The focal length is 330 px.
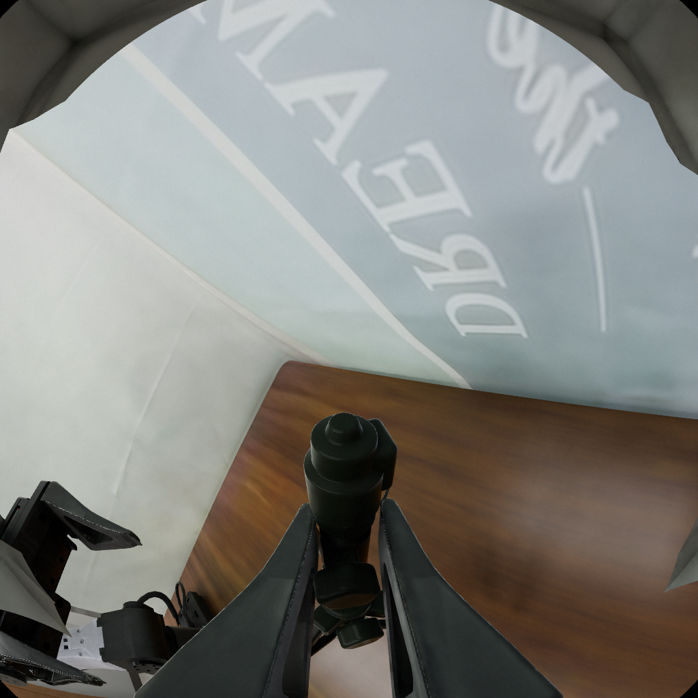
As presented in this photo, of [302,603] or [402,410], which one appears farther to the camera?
[402,410]

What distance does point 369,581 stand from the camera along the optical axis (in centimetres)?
7.4

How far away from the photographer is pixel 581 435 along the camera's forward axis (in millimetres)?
212

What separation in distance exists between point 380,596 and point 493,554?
137 millimetres

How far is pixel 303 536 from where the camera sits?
0.074 m

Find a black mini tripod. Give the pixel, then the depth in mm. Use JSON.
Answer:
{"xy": [339, 499], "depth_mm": 67}

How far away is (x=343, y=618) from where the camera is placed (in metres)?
0.114

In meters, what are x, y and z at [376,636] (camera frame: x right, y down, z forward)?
(0.012, 0.128, 0.108)

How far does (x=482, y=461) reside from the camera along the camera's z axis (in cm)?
25.9

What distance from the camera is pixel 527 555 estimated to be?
7.52 inches

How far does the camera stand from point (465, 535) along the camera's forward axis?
0.761 feet

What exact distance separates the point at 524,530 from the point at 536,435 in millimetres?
79

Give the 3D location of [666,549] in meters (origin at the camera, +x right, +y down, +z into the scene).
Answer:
(0.219, 0.138, 0.121)

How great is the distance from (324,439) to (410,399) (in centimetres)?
28.8

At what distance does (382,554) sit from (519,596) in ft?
0.649

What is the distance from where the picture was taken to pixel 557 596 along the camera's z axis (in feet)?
0.516

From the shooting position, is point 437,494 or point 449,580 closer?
point 449,580

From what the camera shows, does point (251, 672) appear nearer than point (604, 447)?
Yes
